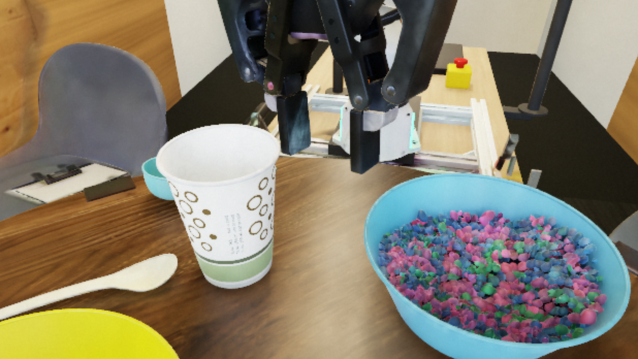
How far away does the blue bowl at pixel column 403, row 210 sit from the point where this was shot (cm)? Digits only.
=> 35.6
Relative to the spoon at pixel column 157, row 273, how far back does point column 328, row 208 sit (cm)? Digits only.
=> 7.7
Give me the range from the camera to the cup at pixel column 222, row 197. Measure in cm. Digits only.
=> 28.4
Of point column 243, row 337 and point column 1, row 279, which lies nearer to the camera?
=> point column 243, row 337
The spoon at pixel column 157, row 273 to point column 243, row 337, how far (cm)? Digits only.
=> 10.2
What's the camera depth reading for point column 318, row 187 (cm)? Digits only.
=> 46.9
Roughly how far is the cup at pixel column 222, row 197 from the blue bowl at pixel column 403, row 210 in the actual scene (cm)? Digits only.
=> 15.5
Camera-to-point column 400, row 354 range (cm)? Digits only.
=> 29.4
